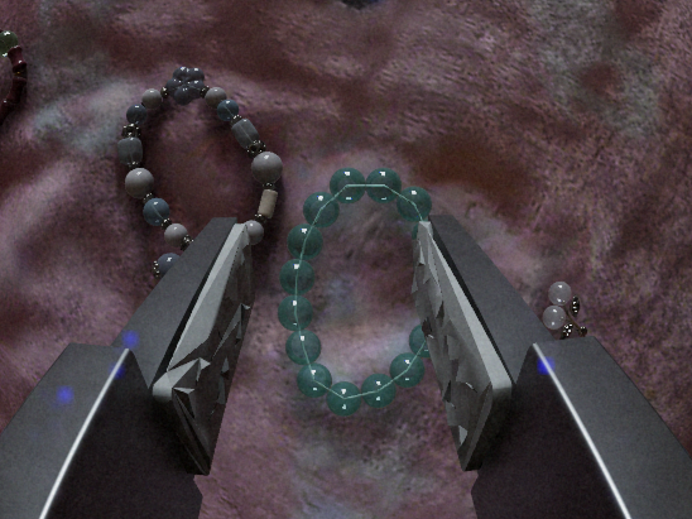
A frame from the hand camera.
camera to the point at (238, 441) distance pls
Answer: Around 122 millimeters.
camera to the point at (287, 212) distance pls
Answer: Around 126 millimeters.
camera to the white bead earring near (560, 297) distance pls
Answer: Around 116 millimeters.
